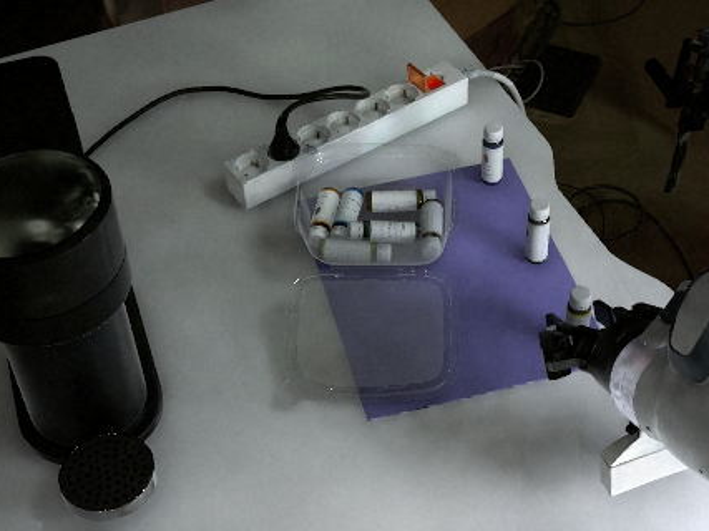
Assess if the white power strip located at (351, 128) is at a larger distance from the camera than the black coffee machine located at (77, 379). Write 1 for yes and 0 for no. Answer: 1
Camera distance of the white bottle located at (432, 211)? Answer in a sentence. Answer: From the look of it, the white bottle located at (432, 211) is 1.41 meters from the camera.
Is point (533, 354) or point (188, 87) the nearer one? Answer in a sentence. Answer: Between point (533, 354) and point (188, 87), the lens is nearest to point (533, 354).
